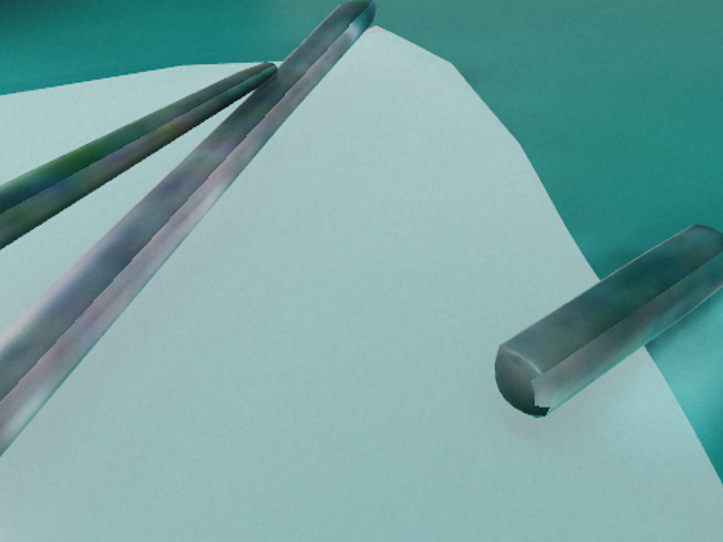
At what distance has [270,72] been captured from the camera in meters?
0.15

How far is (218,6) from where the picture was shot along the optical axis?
29.2 centimetres

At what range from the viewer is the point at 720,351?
8.5cm

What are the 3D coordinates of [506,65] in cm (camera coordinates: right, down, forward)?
(3.8, -5.4, 18.5)

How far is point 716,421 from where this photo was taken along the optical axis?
0.253 ft

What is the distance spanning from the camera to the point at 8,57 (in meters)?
0.27

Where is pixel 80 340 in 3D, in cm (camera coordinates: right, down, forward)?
(-3.1, 0.7, 9.6)

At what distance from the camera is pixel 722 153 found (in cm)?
12.5

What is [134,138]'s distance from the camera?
0.13m

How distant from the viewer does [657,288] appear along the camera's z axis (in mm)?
82

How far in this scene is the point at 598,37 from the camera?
0.19 meters
